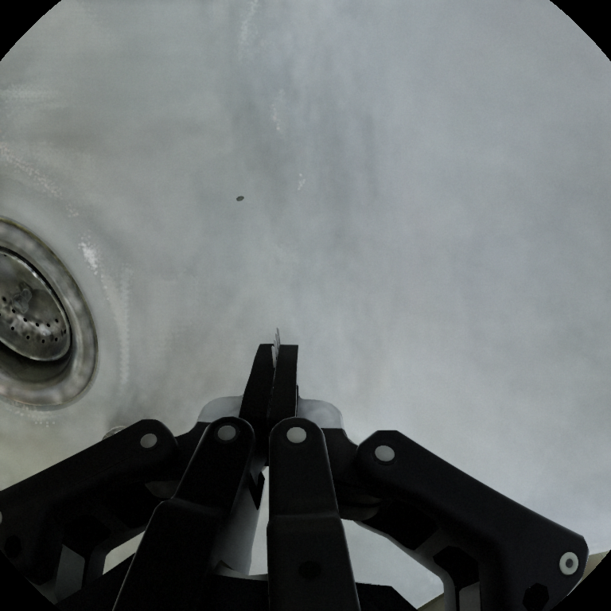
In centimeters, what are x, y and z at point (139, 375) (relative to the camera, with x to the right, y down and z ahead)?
(-8.5, 3.6, 11.7)

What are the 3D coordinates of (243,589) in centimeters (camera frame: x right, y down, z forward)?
(-1.0, 4.4, 2.4)

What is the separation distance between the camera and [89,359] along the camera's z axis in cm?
10.4

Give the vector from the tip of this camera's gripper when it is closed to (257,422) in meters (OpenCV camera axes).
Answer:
(-0.002, 0.006, -0.038)

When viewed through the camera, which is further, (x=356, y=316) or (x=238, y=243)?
(x=356, y=316)

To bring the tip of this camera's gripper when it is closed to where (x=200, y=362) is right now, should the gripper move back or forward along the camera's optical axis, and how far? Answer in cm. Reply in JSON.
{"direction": "forward", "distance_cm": 3.0}

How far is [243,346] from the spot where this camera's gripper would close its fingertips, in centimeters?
4.3

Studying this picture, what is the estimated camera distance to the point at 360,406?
0.186 metres

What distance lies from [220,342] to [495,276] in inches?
4.67

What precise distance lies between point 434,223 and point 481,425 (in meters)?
0.082

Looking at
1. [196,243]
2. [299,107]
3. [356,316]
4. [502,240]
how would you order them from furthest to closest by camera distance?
[356,316] → [196,243] → [299,107] → [502,240]

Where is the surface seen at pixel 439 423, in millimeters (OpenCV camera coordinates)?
(67, 59, 115)

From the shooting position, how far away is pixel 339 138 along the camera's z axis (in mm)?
81

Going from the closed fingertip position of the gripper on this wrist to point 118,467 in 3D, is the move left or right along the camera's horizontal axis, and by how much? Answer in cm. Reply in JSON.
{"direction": "left", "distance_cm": 3.0}

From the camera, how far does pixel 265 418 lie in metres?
0.061

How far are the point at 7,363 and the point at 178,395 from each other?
123mm

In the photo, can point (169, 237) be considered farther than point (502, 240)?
Yes

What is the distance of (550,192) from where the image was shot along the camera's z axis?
0.119 ft

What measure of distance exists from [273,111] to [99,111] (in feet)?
0.210

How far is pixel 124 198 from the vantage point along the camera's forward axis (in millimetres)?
78

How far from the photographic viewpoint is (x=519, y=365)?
62 mm

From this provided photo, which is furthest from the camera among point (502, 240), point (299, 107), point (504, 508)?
point (299, 107)

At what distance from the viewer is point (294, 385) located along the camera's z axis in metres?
0.073

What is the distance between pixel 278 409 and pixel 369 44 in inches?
4.20

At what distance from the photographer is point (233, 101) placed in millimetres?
75

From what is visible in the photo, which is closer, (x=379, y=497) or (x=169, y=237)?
(x=379, y=497)

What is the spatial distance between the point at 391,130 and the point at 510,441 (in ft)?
0.385
